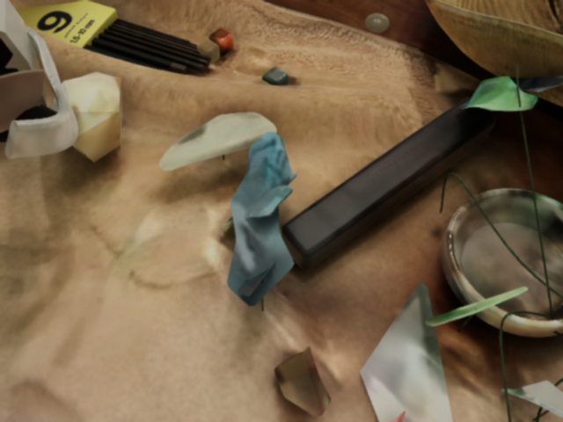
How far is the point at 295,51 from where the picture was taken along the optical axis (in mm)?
392

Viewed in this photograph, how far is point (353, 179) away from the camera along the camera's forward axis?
12.07 inches

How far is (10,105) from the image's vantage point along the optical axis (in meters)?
0.25

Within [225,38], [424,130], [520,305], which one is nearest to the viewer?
[520,305]

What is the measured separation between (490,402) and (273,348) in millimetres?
105

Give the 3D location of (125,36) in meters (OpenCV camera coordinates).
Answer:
(-0.108, -0.121, 0.389)

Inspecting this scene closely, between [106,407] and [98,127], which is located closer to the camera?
[106,407]

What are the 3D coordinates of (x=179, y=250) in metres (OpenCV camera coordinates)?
(-0.055, 0.021, 0.306)

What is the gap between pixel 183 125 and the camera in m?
0.35

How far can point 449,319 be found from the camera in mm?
266

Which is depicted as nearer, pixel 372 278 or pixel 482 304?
pixel 482 304

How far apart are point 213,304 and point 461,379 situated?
0.13 meters

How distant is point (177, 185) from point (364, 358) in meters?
0.15

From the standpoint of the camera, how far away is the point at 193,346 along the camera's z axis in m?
0.28

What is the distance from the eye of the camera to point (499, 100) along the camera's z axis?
0.984 ft

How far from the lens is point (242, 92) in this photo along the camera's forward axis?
34.6 cm

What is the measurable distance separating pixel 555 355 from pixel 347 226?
11.9cm
